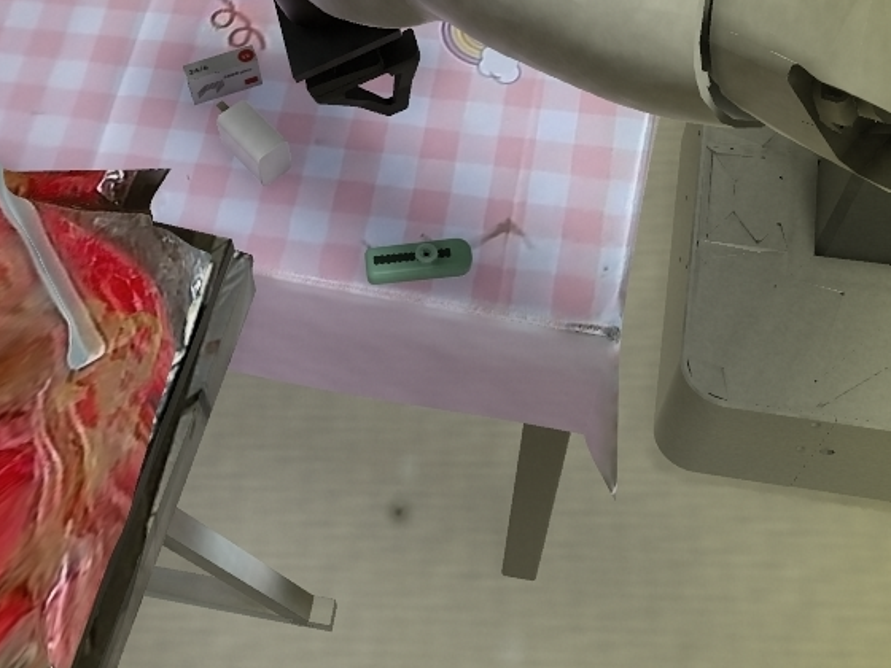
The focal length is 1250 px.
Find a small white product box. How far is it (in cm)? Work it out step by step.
Location: (210, 83)
Endpoints: (188, 85), (259, 63)
Size in pixels = √((259 − 188)² + (85 − 63)²) = 74 px
Real size ≈ 5.3 cm
Distance = focal length × real size / size in pixels = 1250 × 5.3 / 74 = 89.5 cm
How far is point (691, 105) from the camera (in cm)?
40.2
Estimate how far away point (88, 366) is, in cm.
76.1
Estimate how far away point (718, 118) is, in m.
0.404
